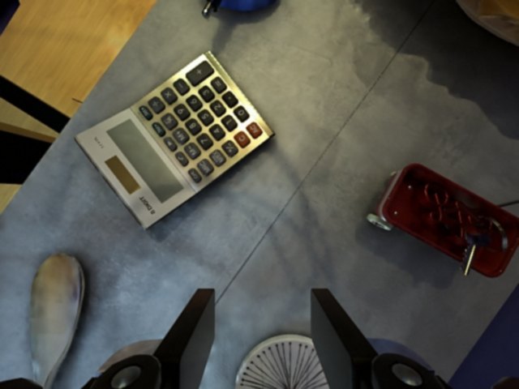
**Question:** Looking at the gripper, is the grey calculator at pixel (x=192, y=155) off to its left or its right?
**Answer:** left

**Question:** To point the jaws dead-on at pixel (x=181, y=176), how much should they move horizontally and vertically in the gripper's own frame in millimeters? Don't use digits.
**Answer:** seventy-one millimetres to the left, then sixty-seven millimetres up

**Question:** how should the end effector move to reach pixel (x=215, y=127), relative to itself
(Unit: millimeters) Don't use digits.
**Answer:** forty-one millimetres to the left, then one hundred eleven millimetres up, then eighty-nine millimetres forward

**Question:** Operator check: the wooden spoon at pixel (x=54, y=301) left or right of TCP?
**Answer:** left

